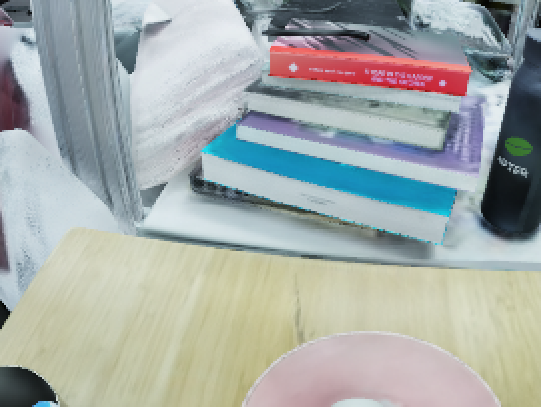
* **the black bottle at (520, 204) depth:** 18 in
* **the point at (440, 314) observed depth:** 14 in
* **the point at (112, 306) distance from lens:** 15 in
* **the point at (310, 146) distance from viewpoint:** 20 in
